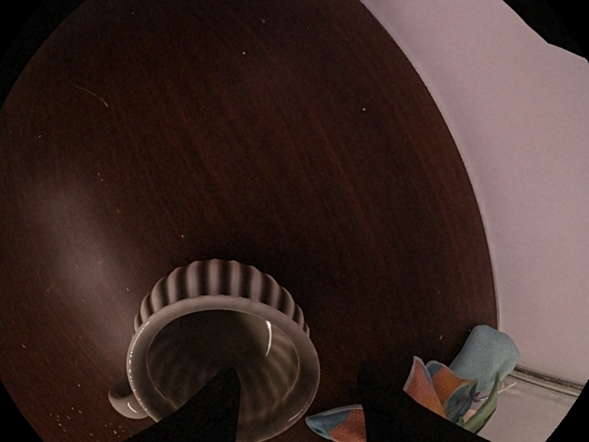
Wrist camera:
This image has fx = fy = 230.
the green towel located at x=498, y=377 distance from lens	0.155 m
pixel x=428, y=156 distance from lens	0.223 m
pixel x=281, y=345 distance from lens	0.145 m
pixel x=259, y=288 distance from lens	0.101 m
pixel x=460, y=278 distance from lens	0.237 m
